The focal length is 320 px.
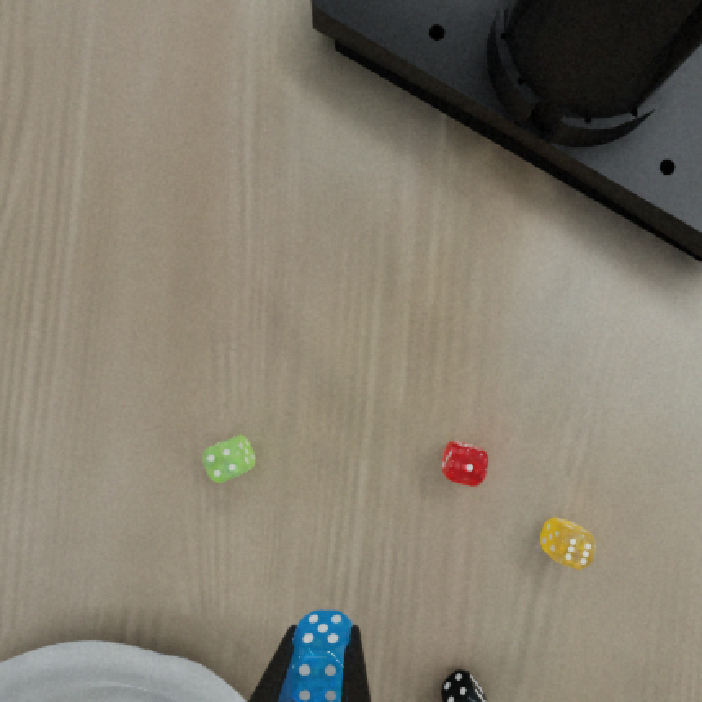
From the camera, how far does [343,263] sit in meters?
0.139

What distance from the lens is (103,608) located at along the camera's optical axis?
13.1 cm

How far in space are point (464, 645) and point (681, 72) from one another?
241 millimetres

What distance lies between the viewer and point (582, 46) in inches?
3.76

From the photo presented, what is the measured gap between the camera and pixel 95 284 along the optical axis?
144mm

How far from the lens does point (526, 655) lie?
118 mm

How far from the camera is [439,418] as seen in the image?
0.130m

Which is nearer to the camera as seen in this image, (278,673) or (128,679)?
(278,673)

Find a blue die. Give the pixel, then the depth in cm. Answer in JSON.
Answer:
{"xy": [315, 637], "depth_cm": 7.3}

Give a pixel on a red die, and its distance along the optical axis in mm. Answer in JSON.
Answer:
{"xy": [454, 462], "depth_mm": 114}

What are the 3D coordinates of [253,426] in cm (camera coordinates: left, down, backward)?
(3.9, 3.2, -13.5)

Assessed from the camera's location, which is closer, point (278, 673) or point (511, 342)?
point (278, 673)

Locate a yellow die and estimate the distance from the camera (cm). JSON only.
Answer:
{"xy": [570, 544], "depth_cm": 10.9}

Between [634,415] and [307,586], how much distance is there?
0.156m

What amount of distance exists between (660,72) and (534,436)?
0.126m

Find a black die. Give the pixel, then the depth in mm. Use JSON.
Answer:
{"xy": [451, 693], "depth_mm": 112}

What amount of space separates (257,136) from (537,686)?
259mm

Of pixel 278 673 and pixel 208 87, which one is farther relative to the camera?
pixel 208 87

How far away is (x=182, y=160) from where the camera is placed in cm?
14.7

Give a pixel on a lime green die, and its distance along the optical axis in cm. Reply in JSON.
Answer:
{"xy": [227, 467], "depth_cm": 11.9}

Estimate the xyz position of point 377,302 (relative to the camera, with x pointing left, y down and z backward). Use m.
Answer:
(-0.012, -0.019, -0.136)

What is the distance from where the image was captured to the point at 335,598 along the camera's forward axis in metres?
0.126
